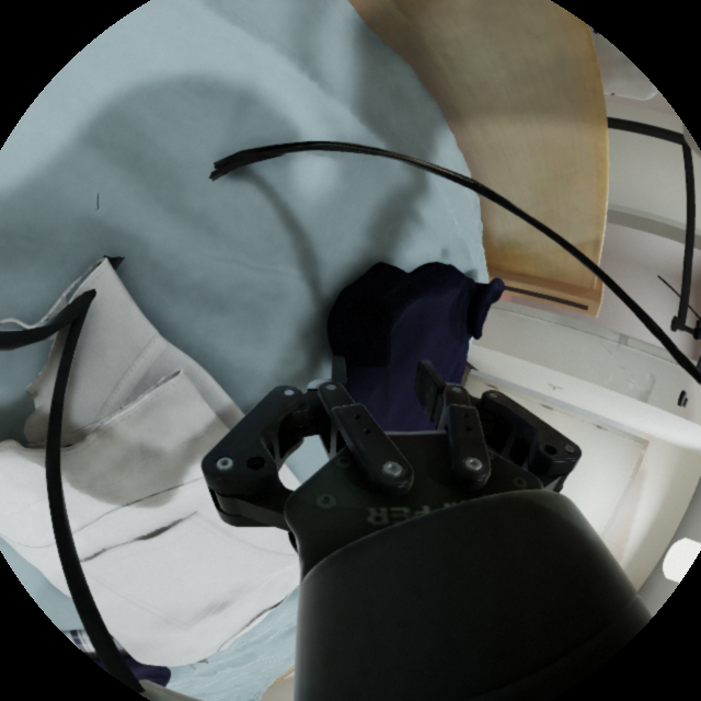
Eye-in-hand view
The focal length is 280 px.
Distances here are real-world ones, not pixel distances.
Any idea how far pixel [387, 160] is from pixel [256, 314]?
Somewhere around 14.2 centimeters.
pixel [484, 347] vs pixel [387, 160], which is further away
Pixel [484, 347], I'd say.
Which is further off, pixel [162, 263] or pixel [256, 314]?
That's pixel [256, 314].
